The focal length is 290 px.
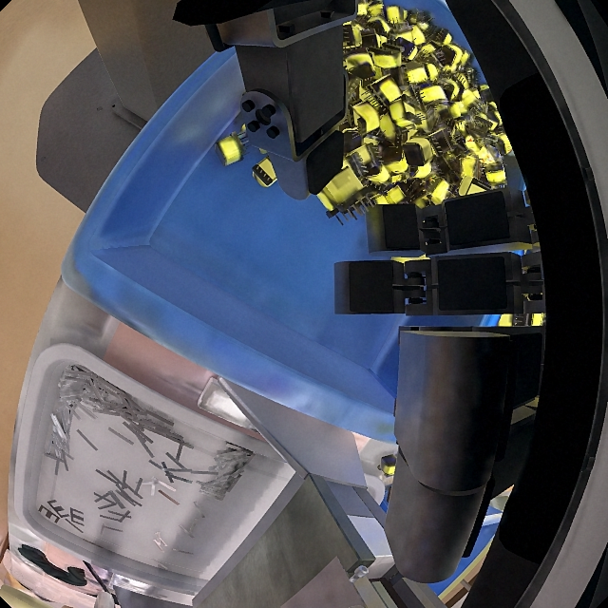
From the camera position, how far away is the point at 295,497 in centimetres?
12.6

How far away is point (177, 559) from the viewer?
20.8 cm

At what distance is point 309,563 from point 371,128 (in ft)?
0.80

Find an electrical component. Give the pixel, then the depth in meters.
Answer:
(336,200), 0.119 meters

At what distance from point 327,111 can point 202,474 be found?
0.26m

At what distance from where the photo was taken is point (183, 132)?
0.13 metres

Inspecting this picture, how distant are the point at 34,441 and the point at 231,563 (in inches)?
7.42

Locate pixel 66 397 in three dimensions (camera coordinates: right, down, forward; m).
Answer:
(-0.186, 0.074, 0.167)

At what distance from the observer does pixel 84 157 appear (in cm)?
40.0

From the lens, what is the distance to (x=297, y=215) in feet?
0.69

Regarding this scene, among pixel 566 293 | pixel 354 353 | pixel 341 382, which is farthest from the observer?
pixel 354 353

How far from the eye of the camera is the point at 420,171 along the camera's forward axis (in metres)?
0.19

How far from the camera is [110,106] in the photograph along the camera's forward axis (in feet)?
1.28

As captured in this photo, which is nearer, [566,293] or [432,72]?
[566,293]

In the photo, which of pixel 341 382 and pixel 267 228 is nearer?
pixel 341 382

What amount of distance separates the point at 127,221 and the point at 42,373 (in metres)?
0.14

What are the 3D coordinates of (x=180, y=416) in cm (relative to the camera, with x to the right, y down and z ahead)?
(-8.7, 8.0, 18.2)

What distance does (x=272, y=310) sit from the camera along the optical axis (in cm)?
21.4
